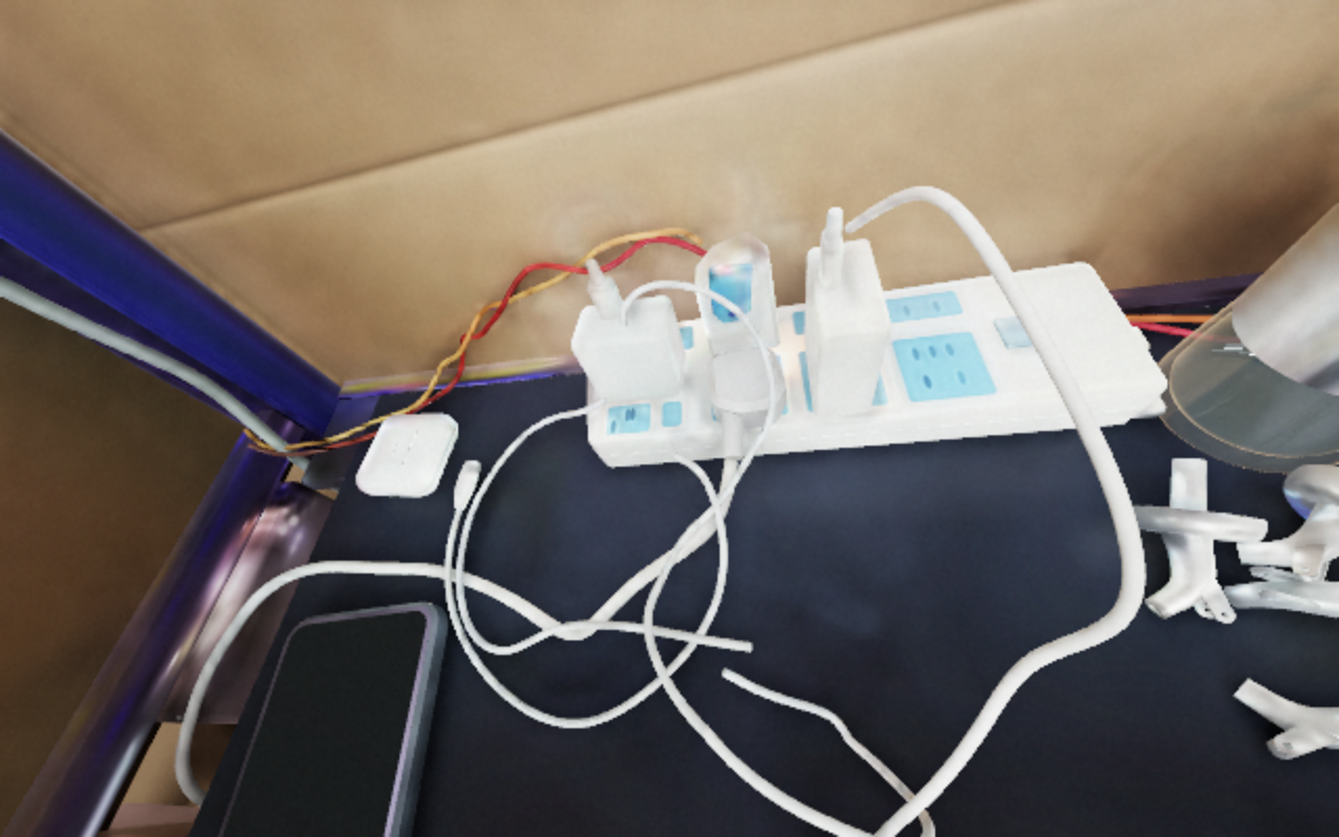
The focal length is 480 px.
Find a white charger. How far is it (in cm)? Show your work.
Position in the image: (837, 381)
Opposite edges: (847, 242), (847, 413)
Size in pixels = 413 - 242 = 171 px
Actual size ≈ 6.6 cm
Distance = focal length * actual size / size in pixels = 480 * 6.6 / 171 = 18.5 cm
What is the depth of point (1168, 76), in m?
0.16
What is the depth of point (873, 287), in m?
0.17
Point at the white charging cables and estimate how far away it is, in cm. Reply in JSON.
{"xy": [840, 831], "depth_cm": 11.1}
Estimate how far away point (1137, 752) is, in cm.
15.2
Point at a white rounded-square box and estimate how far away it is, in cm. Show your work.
Position in the image: (396, 457)
Opposite edges: (389, 495), (429, 414)
Size in pixels = sqrt((429 - 389)^2 + (495 - 414)^2) = 90 px
Actual size ≈ 4.7 cm
Distance = focal length * actual size / size in pixels = 480 * 4.7 / 90 = 25.1 cm
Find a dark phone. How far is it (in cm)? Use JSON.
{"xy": [371, 706], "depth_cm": 19.6}
